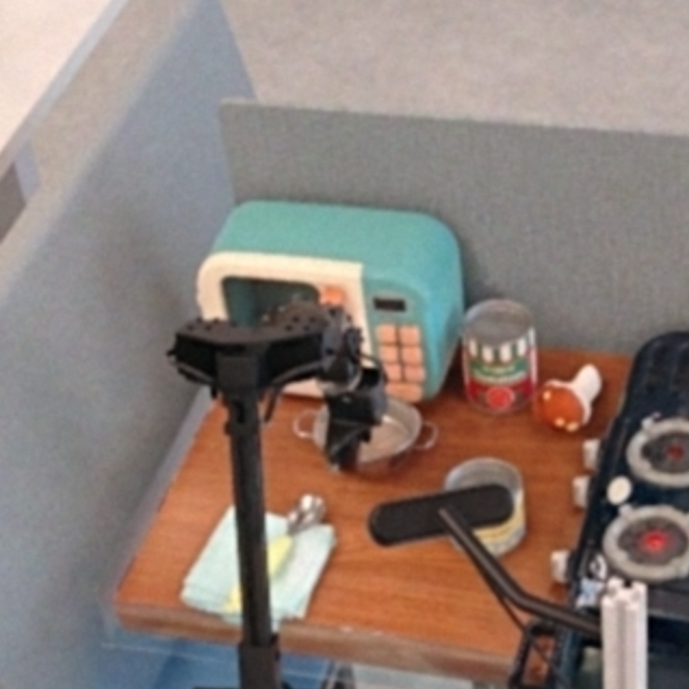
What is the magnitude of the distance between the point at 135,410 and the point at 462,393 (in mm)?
316

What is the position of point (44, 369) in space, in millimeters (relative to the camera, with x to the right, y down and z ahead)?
(-266, 23, 1670)

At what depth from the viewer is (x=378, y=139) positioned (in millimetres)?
1721

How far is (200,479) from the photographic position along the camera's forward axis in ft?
5.646

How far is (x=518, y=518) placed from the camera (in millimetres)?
1596

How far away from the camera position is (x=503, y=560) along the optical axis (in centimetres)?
159.8

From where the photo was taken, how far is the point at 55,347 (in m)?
1.688

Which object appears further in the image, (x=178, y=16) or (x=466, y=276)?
(x=178, y=16)

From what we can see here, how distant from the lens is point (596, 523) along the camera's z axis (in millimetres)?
1558

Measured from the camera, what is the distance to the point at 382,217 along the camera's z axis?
1738 mm

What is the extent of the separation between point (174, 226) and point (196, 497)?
32.8 centimetres

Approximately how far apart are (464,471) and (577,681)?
9.14 inches

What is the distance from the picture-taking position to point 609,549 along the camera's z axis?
151.9 centimetres

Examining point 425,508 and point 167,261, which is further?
point 167,261

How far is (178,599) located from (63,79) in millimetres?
878

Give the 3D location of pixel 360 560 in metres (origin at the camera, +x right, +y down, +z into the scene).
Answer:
(0.014, 0.188, 1.618)

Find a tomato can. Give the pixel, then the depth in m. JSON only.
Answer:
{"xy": [501, 349], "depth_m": 1.696}

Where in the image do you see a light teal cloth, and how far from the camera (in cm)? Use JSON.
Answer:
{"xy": [287, 579], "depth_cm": 159.8}

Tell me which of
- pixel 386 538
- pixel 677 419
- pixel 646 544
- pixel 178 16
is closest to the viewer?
pixel 386 538
